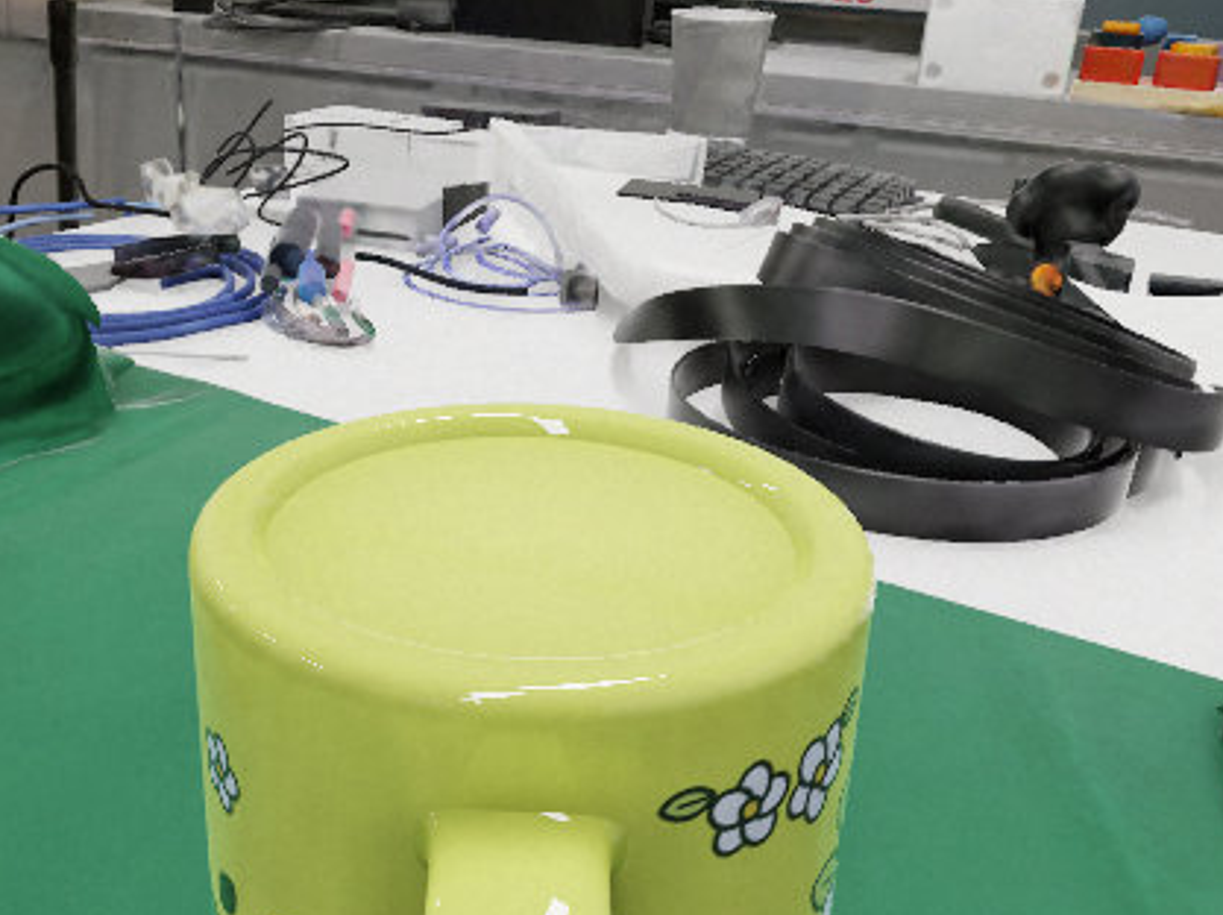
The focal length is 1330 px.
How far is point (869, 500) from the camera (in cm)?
52.4
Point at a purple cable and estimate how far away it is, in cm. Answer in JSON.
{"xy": [429, 250], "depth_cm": 88.8}
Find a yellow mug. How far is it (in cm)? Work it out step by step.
Location: (538, 623)
Opposite edges: (208, 853), (838, 853)
Size in pixels = 838 − 208 = 630 px
Physical size ≈ 7.4 cm
Depth = focal length × physical size / size in pixels = 1330 × 7.4 / 630 = 15.6 cm
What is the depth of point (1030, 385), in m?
0.52
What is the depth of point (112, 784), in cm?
32.1
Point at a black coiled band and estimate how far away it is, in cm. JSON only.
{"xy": [1007, 347], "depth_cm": 52.2}
